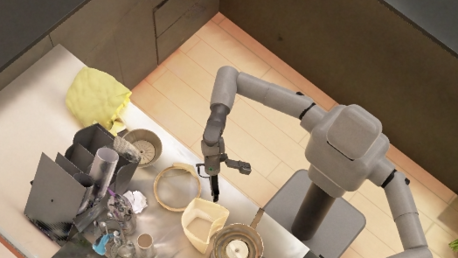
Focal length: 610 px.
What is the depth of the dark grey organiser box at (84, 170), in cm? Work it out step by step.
Real span ≈ 49.4 cm
Endpoints: (30, 220), (120, 138)
Apparent span = √((120 − 30)² + (220 − 138)²) = 122 px
Distance from the camera = focal length × real span ÷ apparent span = 610 × 49.4 ÷ 122 = 247.0 cm
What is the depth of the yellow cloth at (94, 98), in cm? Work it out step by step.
Real span ≈ 24.8 cm
Endpoints: (71, 83), (117, 114)
Apparent span = √((117 − 71)² + (114 − 83)²) = 55 px
Distance from the camera = focal length × real span ÷ apparent span = 610 × 24.8 ÷ 55 = 275.1 cm
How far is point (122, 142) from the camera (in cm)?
241.5
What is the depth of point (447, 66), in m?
2.926
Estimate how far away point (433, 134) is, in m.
3.378
